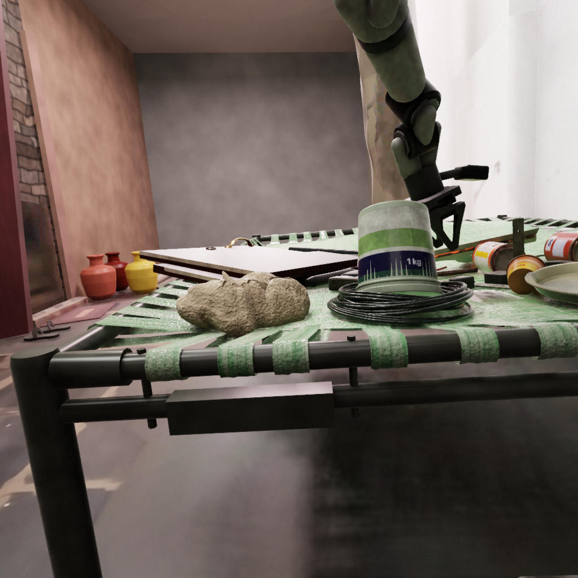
- Measure how far the spot at pixel x=425, y=302 and the black wire coil at pixel x=362, y=306 are from each other. In cm, please. Digits only.
= 7.3
- Now find how far the cabinet door at pixel x=303, y=265 is from the spot at pixel x=379, y=63. In cm, please. Digits only.
= 40.4
- Please determine whether the cabinet door at pixel x=303, y=265 is closer to the camera than the black wire coil at pixel x=362, y=306.
= no
- Quick one: depth of the spot at pixel x=48, y=478, in cm? Digits only.
= 39.6
- Determine the distance from the spot at pixel x=45, y=450 to the spot at pixel x=398, y=203. In cm, please. Digits only.
= 47.3
- Give me the range from the camera to the spot at pixel x=398, y=203. In cm, please. Digits only.
= 56.0
- Can you measure the spot at pixel x=344, y=301 to the spot at pixel x=48, y=478, in cm? Digits only.
= 37.4
- Camera-to-spot at pixel x=402, y=294 range, in cm? Digits only.
= 51.8
